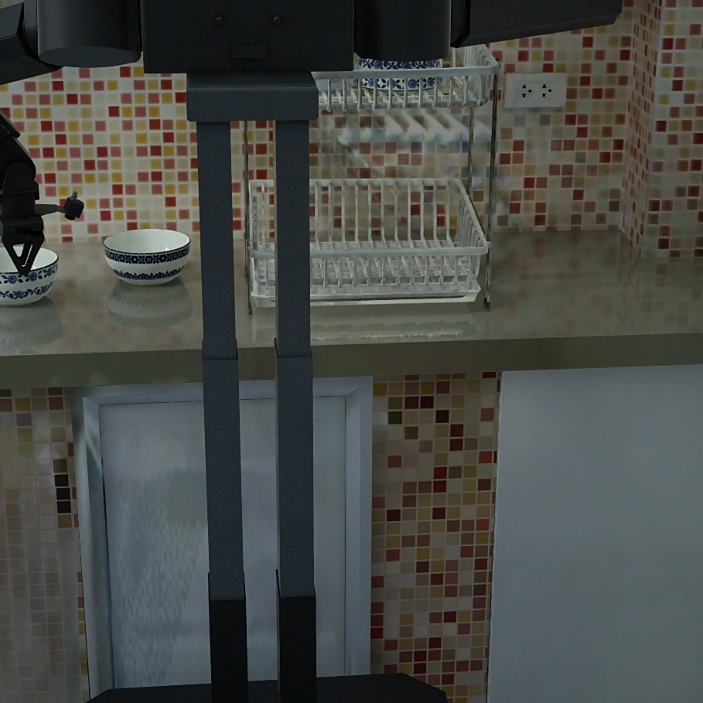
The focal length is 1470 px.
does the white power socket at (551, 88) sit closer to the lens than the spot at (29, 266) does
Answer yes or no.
no
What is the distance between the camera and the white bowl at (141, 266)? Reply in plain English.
Depth: 2.54 m.
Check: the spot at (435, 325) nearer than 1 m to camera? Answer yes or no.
no
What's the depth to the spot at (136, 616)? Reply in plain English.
That's 2.48 m.
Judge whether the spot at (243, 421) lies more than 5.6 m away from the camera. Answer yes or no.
no
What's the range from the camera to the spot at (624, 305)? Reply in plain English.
About 2.50 m.
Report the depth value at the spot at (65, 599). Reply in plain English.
About 2.45 m.
